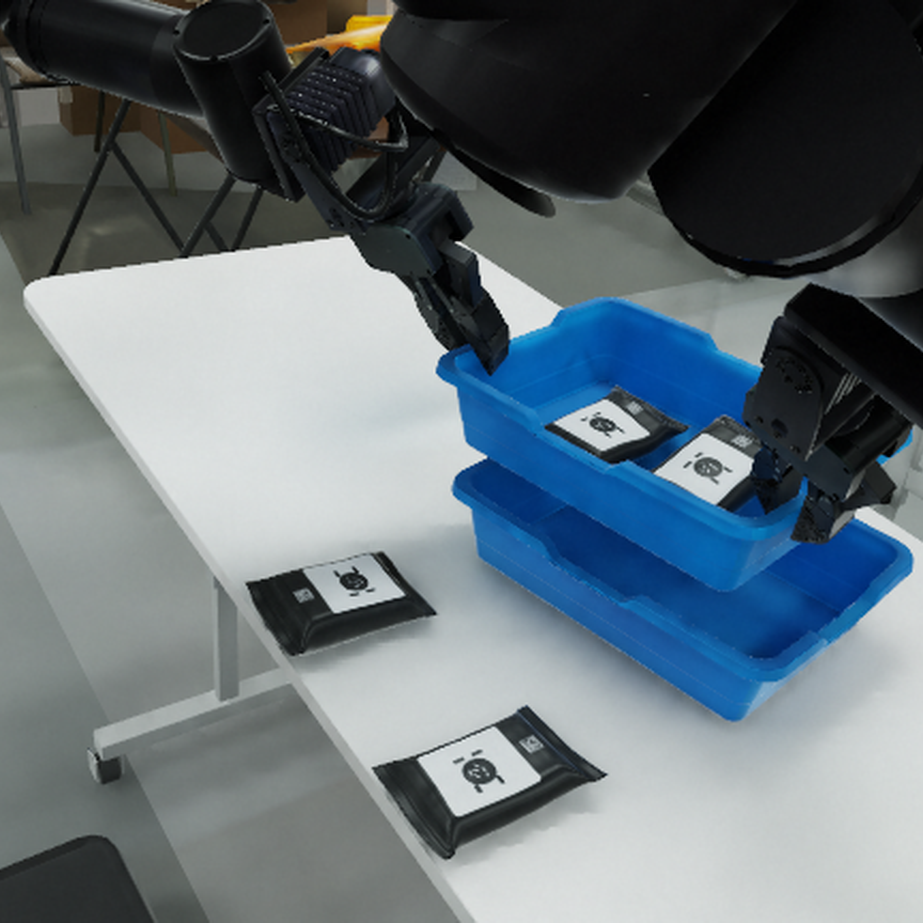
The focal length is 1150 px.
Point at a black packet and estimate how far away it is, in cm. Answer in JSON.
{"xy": [530, 763], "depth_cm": 75.8}
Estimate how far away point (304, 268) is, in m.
1.509
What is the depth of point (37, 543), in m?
2.172
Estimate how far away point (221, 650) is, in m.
1.689
